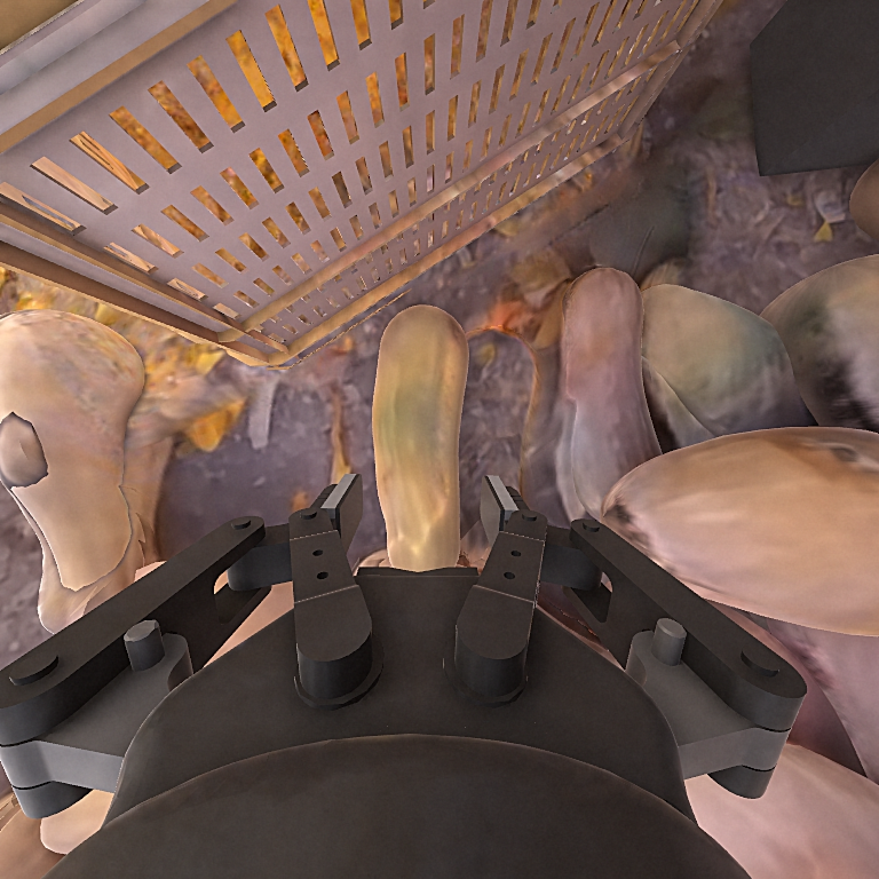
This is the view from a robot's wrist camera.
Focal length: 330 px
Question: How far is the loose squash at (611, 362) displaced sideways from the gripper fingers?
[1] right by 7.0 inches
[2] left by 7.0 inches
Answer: 1

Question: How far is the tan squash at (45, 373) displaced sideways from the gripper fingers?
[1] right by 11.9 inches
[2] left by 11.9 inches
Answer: 2

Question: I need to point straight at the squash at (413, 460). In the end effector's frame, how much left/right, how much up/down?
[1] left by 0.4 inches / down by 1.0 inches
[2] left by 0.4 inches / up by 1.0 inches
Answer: 1

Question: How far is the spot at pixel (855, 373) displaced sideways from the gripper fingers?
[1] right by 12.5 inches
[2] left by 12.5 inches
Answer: 1

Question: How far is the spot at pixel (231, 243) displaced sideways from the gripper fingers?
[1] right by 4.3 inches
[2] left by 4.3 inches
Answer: 2

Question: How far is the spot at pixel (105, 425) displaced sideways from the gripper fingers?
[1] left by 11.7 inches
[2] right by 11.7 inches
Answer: 1

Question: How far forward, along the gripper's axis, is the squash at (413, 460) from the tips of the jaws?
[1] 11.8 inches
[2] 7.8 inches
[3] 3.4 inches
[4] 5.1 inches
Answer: 4

